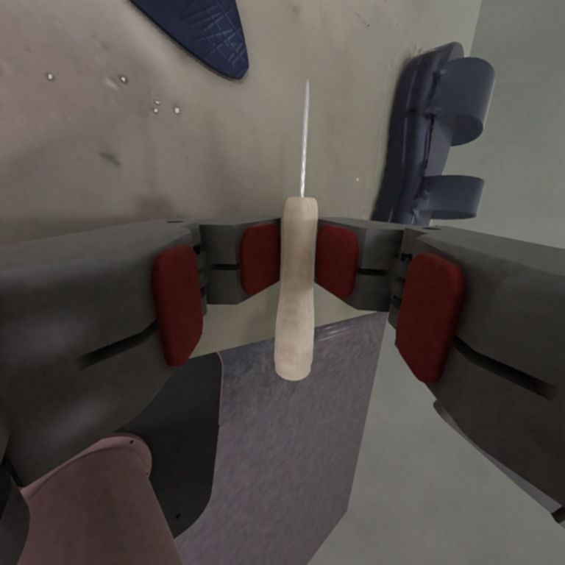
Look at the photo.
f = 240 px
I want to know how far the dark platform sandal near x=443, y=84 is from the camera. ~26.5 centimeters
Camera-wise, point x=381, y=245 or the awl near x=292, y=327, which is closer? Point x=381, y=245
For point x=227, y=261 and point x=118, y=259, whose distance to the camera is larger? Point x=227, y=261
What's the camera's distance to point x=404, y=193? ~30.0 centimeters
